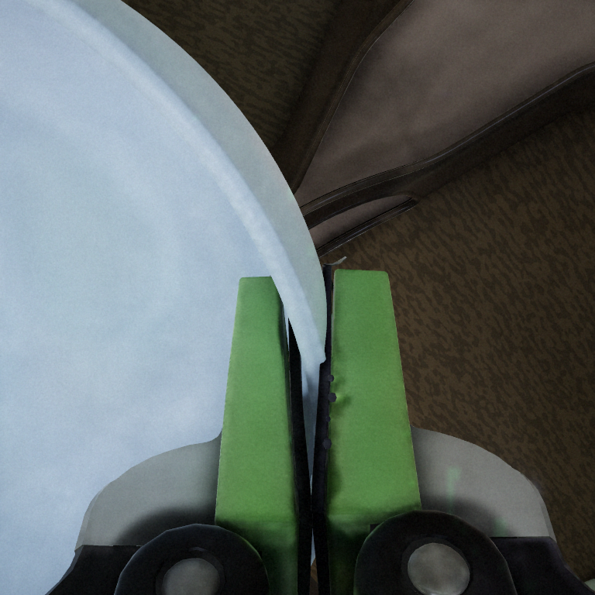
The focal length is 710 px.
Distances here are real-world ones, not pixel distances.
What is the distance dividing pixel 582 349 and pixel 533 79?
0.380 ft

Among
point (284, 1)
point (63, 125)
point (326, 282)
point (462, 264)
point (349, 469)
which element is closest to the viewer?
point (349, 469)

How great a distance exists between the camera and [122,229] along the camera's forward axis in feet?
0.43

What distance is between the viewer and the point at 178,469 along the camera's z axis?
6.9 cm

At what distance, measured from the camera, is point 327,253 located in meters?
0.31

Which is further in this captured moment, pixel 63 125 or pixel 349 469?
pixel 63 125

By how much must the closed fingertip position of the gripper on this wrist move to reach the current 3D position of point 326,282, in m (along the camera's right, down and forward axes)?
(0.002, -0.008, -0.011)

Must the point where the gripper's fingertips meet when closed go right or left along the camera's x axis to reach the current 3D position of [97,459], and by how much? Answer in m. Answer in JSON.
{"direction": "left", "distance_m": 0.041}

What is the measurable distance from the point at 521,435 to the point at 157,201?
0.25 m

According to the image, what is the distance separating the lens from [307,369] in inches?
2.93

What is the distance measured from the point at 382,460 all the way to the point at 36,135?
91 millimetres

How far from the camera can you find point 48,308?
0.14 metres

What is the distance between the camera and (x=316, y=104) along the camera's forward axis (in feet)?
0.87

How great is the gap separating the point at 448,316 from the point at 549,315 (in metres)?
0.04

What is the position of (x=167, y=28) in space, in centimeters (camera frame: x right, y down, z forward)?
(-5.1, -10.7, 28.1)

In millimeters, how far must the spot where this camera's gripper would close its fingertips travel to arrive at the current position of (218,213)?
32

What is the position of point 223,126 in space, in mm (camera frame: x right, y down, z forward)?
(-7, -17, 71)

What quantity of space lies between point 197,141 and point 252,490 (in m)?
0.03

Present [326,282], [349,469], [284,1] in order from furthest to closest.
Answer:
[284,1] → [326,282] → [349,469]

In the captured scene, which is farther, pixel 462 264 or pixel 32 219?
pixel 462 264

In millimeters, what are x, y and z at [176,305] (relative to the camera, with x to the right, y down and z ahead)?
(-23, 2, 133)

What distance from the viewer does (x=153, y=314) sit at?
0.14 m

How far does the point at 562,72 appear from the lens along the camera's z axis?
26.0cm

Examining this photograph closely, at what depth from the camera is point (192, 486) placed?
0.220ft

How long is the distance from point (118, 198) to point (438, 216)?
18.7cm

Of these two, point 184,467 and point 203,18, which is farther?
point 203,18

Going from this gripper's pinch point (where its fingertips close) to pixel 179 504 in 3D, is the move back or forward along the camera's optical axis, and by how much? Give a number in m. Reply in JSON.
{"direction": "back", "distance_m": 0.032}
